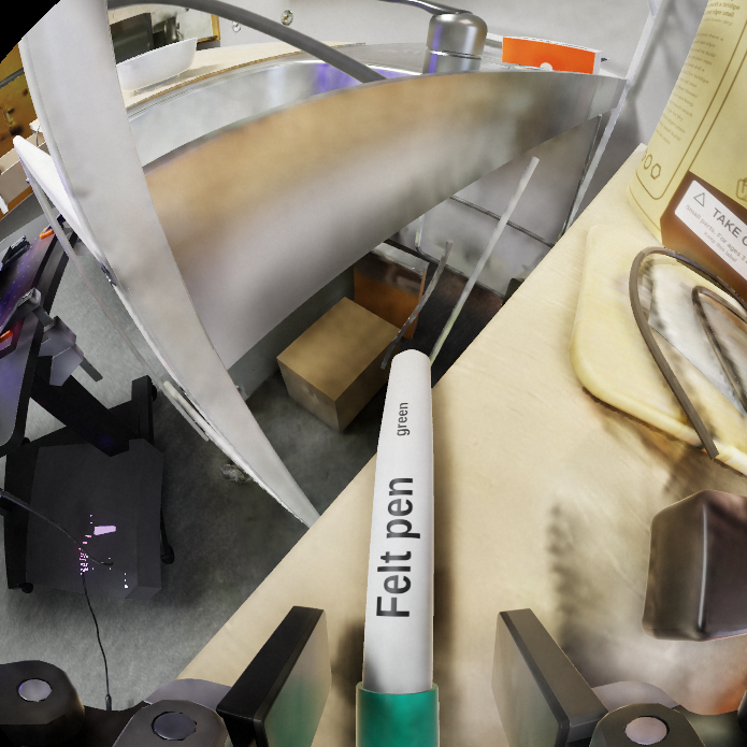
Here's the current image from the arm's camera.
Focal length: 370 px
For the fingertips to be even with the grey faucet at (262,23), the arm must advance 1.9 cm.
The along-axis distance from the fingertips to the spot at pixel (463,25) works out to 4.9 cm.
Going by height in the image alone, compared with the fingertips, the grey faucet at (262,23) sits higher.
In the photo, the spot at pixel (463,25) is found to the right of the gripper.
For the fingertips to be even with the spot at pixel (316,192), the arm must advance 4.1 cm.
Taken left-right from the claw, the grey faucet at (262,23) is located 8.9 cm to the left.
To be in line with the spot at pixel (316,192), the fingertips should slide 3.7 cm to the left.
